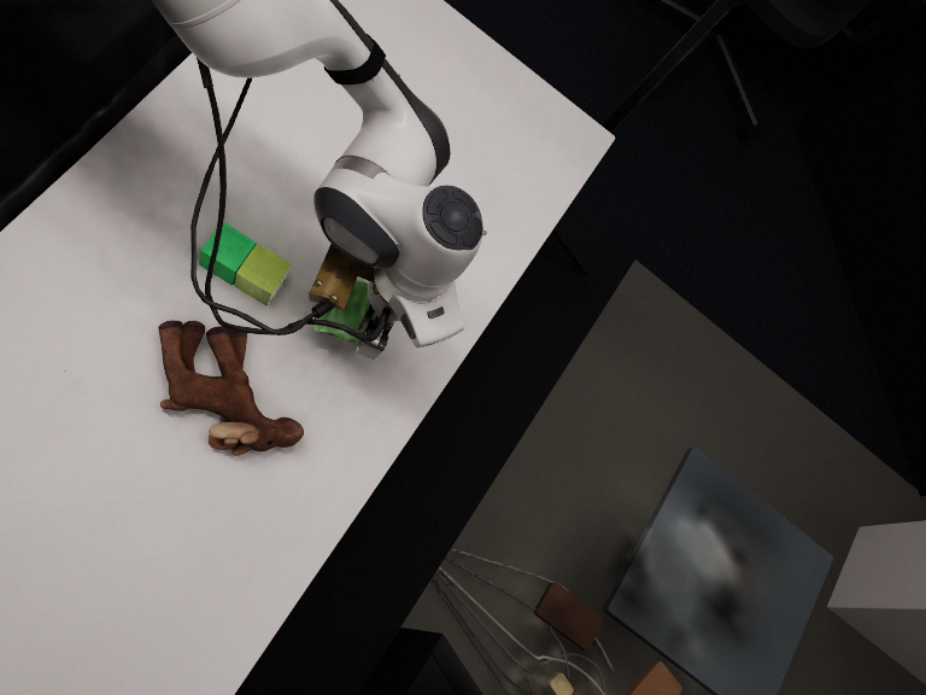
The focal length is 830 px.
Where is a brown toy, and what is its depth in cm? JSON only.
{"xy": [236, 396], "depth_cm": 108.9}
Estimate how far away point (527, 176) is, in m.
1.394
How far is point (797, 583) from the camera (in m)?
2.189
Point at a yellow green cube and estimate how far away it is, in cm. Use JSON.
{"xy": [259, 264], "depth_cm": 114.6}
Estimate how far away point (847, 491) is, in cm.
235.5
